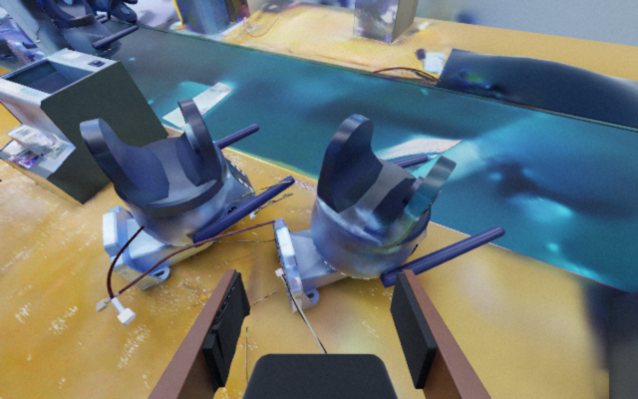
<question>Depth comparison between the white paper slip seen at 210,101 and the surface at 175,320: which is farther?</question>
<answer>the white paper slip seen at 210,101</answer>
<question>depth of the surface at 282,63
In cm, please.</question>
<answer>64.9 cm</answer>
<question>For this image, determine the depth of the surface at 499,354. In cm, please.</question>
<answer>24.9 cm</answer>
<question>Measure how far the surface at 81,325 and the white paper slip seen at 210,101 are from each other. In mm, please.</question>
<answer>456 mm</answer>
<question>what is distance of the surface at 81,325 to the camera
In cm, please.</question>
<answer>27.4 cm</answer>
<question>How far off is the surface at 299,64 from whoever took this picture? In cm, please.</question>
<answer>64.3 cm</answer>
